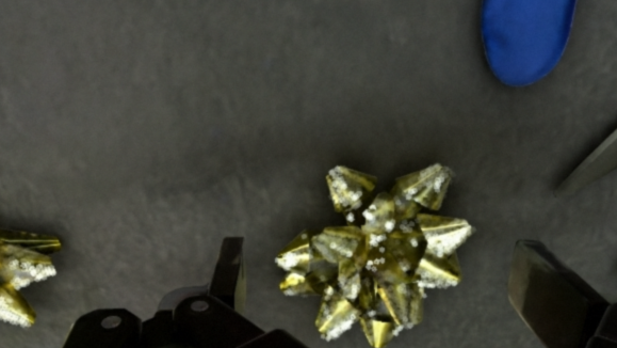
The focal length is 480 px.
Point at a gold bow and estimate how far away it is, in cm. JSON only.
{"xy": [376, 237], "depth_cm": 17.7}
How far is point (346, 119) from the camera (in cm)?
16.4
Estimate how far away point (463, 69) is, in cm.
15.6
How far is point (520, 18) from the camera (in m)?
0.141
